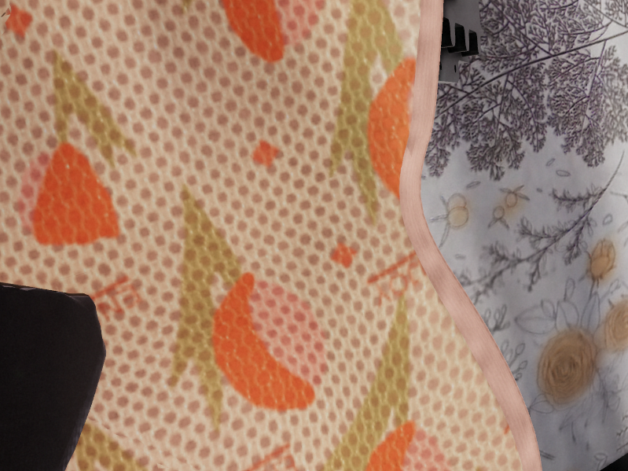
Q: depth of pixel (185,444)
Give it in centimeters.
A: 16.6
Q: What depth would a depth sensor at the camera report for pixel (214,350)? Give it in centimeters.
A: 16.4
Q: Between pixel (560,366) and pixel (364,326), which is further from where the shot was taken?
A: pixel (560,366)
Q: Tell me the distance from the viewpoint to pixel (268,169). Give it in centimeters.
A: 16.2
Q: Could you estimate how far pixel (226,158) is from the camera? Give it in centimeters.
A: 15.9
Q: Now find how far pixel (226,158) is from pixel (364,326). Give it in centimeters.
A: 4.9
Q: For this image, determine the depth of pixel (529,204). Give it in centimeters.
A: 33.7
